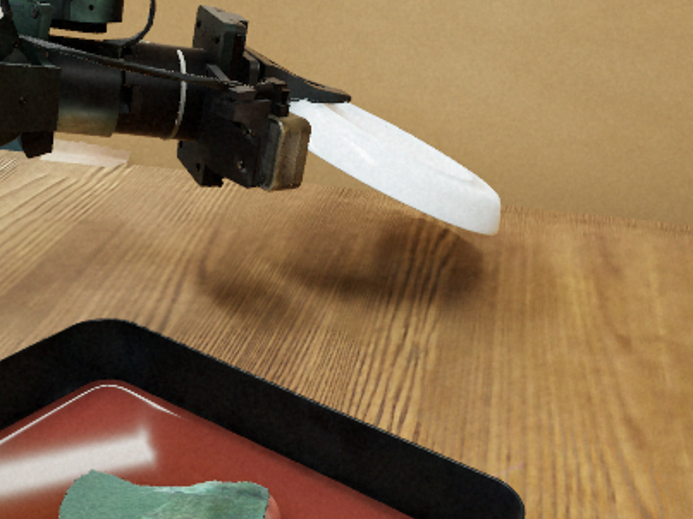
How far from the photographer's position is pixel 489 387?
0.640 metres

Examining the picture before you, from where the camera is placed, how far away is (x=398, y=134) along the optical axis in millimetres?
768

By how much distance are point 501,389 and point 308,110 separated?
20.4cm

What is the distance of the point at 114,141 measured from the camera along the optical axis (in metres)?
0.940

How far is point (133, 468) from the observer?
1.743 ft

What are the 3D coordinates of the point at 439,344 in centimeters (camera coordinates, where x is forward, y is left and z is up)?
(68.4, -5.8, -5.3)

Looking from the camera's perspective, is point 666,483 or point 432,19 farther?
point 432,19

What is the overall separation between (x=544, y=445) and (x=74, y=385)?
0.838 ft

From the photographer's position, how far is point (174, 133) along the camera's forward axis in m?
0.657

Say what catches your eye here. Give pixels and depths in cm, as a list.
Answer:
- plate (413,186): 65.4 cm

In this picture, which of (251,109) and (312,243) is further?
(312,243)

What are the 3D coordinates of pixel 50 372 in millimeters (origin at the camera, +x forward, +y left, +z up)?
(575, 157, -60)

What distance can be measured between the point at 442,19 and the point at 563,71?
0.101 metres

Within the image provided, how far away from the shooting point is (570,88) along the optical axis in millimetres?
858

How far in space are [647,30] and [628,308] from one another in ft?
0.739

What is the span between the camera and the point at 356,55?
0.875 meters

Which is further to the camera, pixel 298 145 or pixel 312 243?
pixel 312 243

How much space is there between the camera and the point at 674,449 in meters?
0.594
